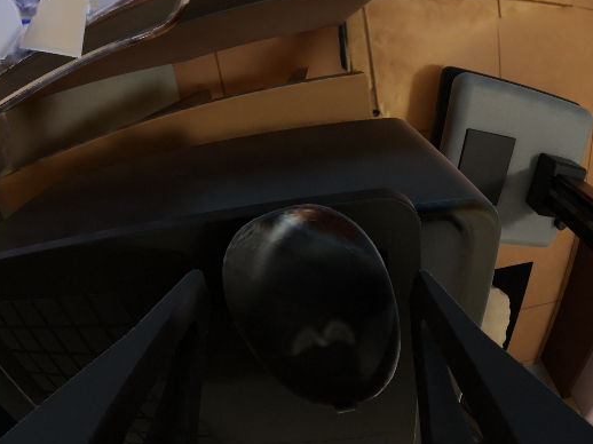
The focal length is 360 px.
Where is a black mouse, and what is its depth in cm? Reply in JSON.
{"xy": [341, 334], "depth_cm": 9.2}
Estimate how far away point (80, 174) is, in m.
0.28
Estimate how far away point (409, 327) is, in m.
0.13
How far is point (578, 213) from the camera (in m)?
0.67
